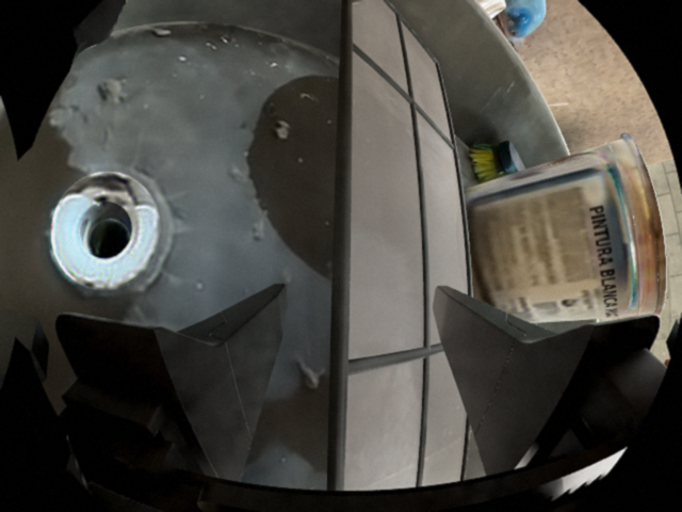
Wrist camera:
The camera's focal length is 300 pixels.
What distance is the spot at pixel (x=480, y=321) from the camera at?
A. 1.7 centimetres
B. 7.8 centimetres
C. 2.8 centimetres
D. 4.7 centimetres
B
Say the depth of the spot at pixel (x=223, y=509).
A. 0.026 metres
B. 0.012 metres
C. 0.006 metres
A
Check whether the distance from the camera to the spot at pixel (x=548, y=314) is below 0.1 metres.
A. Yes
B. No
B
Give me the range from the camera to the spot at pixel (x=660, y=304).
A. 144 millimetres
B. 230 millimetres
A
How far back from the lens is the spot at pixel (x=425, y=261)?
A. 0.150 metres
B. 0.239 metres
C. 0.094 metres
A
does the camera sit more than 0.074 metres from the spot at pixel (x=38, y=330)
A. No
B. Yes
A
